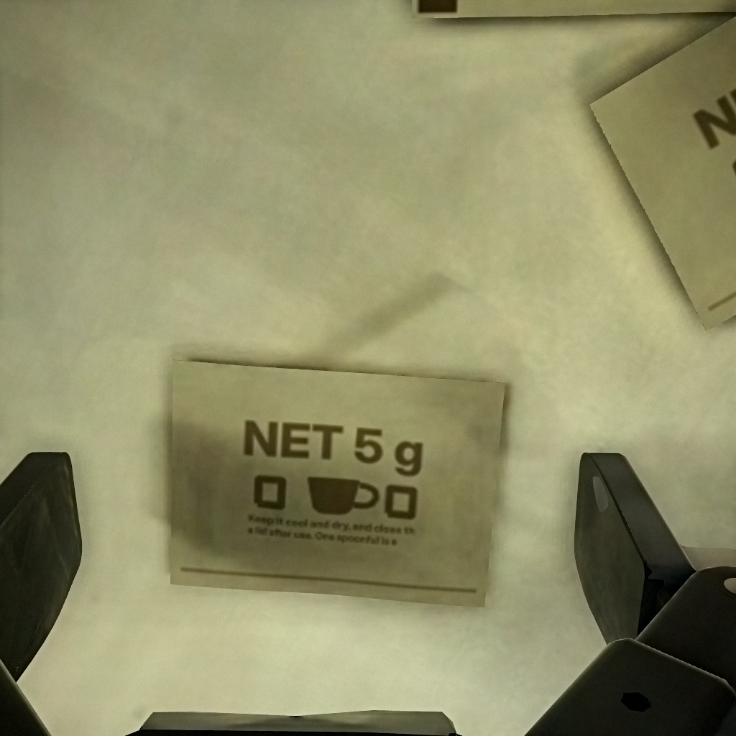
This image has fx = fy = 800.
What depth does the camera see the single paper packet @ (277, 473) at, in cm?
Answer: 15.4 cm
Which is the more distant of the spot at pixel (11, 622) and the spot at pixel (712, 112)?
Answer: the spot at pixel (712, 112)
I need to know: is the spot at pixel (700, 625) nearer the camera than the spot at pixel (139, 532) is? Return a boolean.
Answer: true
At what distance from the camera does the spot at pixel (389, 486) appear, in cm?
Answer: 15.5 cm
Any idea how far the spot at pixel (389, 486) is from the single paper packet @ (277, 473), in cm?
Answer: 2.2 cm
